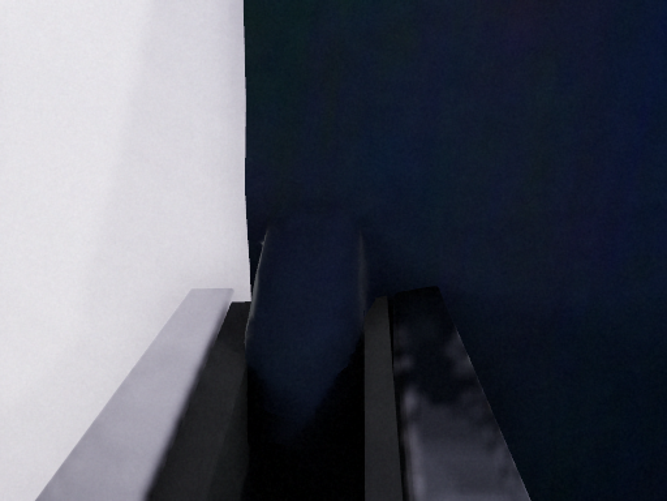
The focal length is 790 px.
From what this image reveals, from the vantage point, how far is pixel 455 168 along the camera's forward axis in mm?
68

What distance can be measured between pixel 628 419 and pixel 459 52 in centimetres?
4.1

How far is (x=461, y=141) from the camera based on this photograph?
0.224 feet

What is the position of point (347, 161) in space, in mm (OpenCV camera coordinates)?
(1, -7, 67)

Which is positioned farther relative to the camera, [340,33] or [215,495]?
[340,33]

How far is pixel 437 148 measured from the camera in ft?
0.222

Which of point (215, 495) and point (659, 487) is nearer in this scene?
point (215, 495)

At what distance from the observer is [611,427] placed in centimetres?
8.1

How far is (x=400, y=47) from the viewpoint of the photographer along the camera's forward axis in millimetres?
67

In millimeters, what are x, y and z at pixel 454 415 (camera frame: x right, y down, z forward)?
(8, 10, 50)

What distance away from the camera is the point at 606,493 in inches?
3.31

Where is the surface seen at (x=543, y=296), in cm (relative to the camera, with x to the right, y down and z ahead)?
(2.0, 0.4, 7.4)

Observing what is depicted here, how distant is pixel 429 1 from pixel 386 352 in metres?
0.030

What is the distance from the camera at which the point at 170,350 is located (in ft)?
0.197

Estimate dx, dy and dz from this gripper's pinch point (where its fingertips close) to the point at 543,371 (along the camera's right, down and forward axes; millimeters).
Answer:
(22, -3, 2)

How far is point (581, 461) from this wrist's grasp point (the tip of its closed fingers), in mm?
29

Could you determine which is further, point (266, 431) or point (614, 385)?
point (614, 385)

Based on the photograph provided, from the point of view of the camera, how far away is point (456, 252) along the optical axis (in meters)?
0.070

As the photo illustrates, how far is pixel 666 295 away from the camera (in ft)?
0.251

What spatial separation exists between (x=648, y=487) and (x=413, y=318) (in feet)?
0.128
